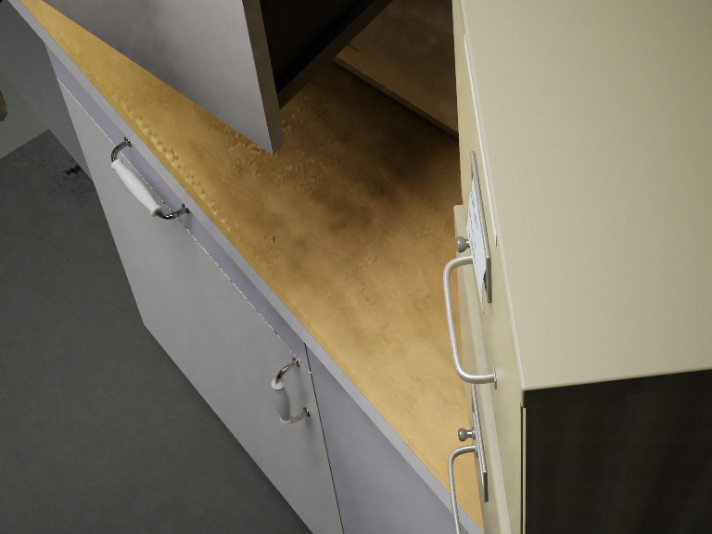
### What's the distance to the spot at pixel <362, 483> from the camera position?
2150 mm

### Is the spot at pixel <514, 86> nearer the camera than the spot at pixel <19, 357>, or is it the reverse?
the spot at pixel <514, 86>

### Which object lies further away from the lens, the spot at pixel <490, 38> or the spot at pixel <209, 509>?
the spot at pixel <209, 509>

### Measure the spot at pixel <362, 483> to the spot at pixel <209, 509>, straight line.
695 mm

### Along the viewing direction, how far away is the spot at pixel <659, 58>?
1085 mm

